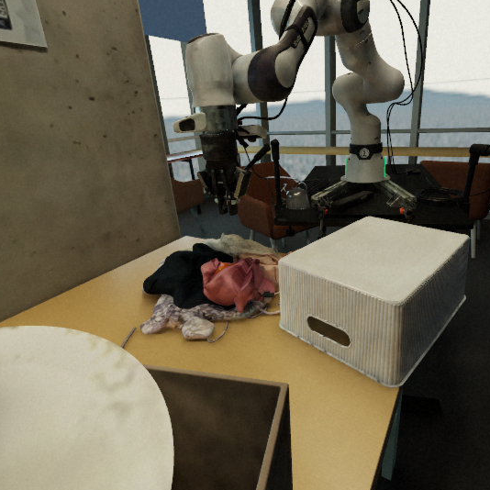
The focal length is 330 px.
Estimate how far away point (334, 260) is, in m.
0.685
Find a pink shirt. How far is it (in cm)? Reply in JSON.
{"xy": [220, 280], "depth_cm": 72.7}
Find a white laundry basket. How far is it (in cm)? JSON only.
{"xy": [352, 272], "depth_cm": 62.2}
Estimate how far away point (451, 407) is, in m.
1.347
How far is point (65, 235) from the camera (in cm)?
91.2
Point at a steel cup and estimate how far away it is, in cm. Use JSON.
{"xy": [298, 200], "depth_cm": 115.7}
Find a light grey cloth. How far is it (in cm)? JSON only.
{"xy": [228, 241], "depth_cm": 88.8}
